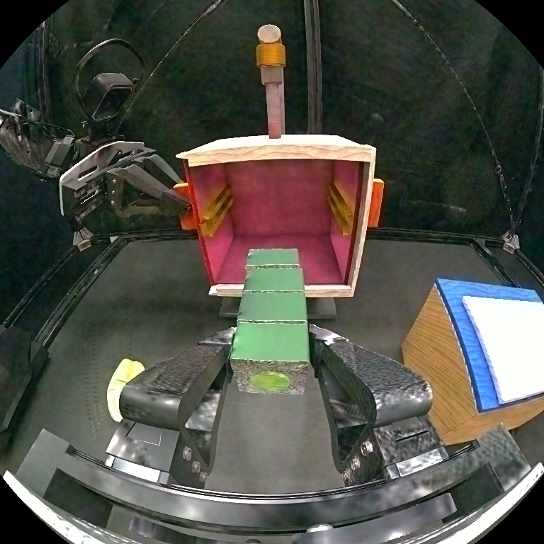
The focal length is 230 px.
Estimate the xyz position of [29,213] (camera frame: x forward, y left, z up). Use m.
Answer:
(0.308, 0.544, 0.131)

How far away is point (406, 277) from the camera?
34.5 cm

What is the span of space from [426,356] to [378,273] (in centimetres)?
19.9

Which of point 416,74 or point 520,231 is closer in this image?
point 416,74

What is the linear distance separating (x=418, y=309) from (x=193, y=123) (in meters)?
0.48

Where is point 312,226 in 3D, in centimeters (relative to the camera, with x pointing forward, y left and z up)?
(31.0, -5.5, 6.2)

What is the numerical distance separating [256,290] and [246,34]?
1.358 feet

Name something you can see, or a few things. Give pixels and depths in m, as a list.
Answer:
- red box [227,185]: 0.282 m
- green rectangular block [285,281]: 0.137 m
- blue rectangular panel [488,389]: 0.090 m

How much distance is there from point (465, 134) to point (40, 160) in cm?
70.4

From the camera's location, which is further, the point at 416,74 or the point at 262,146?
the point at 416,74

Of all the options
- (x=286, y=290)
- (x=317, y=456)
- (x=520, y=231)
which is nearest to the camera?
(x=286, y=290)

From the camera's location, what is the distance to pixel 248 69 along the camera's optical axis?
281mm

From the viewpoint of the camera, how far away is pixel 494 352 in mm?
104

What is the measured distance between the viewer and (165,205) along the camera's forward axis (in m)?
0.21

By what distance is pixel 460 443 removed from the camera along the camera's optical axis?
0.13 metres

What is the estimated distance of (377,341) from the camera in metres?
0.26

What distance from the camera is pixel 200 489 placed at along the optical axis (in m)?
0.04

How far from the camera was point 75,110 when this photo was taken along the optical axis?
291 millimetres
